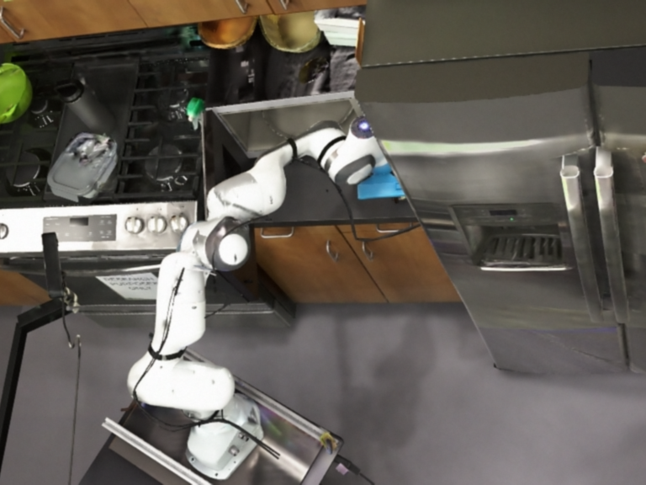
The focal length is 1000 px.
(1) Figure out whether the spot at (619,179) or the spot at (559,285) is nearer the camera. Answer in a sentence.
Solution: Between the spot at (559,285) and the spot at (619,179), the one that comes first in depth is the spot at (619,179).
(2) Figure out whether the spot at (141,144) or the spot at (344,338) is nearer the camera. Answer in a sentence.
Solution: Between the spot at (344,338) and the spot at (141,144), the one that comes first in depth is the spot at (141,144).
(3) Figure out whether the spot at (566,348) or the spot at (283,311) is nearer the camera. Answer in a sentence.
Solution: Between the spot at (283,311) and the spot at (566,348), the one that comes first in depth is the spot at (566,348).
(4) For this image, determine the depth of the spot at (144,48). Measure in centimeters. Answer in a sentence.
Solution: Relative to the camera, the spot at (144,48) sits at a depth of 306 centimetres.
(5) Find the real distance, not the image one, between the spot at (344,338) and the spot at (619,179). Measure in centimeters. Answer in a sentence.
Solution: distance from the spot at (344,338) to the spot at (619,179) is roughly 172 centimetres
